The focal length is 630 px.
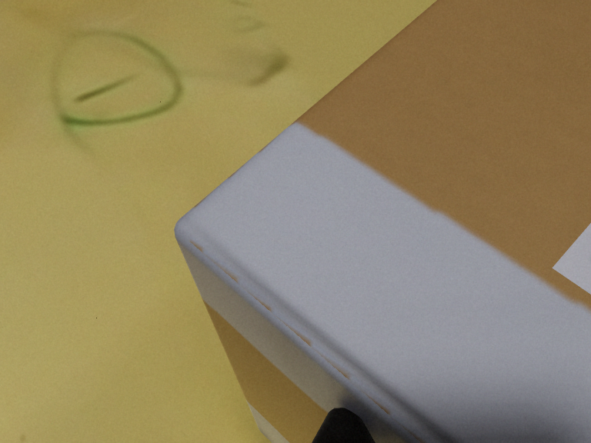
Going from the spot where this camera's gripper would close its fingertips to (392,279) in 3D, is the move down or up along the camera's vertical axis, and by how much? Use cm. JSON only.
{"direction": "up", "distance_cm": 2.9}

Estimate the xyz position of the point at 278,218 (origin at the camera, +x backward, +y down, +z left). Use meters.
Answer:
(-0.113, 0.000, 0.003)

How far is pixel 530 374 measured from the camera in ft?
0.314

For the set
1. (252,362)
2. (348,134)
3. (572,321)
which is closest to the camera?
(572,321)

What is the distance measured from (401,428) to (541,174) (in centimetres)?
5.3

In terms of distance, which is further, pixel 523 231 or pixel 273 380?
pixel 273 380

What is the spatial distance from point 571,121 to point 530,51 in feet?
0.064

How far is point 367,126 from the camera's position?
0.402 feet

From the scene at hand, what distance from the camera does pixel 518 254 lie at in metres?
0.106

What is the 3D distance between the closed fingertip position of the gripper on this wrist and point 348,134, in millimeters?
56

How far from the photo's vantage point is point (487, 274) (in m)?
0.105

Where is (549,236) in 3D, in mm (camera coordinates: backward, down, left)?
(-108, 3, -43)

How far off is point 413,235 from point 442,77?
0.125 ft

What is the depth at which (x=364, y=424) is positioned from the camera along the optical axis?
0.103 metres

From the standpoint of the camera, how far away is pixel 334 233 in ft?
0.363

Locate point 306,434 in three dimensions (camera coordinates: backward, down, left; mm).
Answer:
(-160, 54, -3)

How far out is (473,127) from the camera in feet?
0.397

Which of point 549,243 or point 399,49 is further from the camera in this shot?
point 399,49

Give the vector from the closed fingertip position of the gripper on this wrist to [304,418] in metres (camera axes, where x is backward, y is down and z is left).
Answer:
(-0.032, 0.007, 0.007)

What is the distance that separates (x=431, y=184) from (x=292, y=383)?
0.160 feet

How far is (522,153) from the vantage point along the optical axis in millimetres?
117

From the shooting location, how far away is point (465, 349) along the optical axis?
0.098m

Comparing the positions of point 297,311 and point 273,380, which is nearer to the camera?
point 297,311

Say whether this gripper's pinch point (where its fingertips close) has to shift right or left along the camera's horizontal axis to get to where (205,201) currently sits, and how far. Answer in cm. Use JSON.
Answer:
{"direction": "left", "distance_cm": 2.5}

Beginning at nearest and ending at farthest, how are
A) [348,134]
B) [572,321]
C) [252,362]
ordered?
1. [572,321]
2. [348,134]
3. [252,362]

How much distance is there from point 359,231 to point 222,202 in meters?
0.025

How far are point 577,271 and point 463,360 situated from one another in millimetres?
25
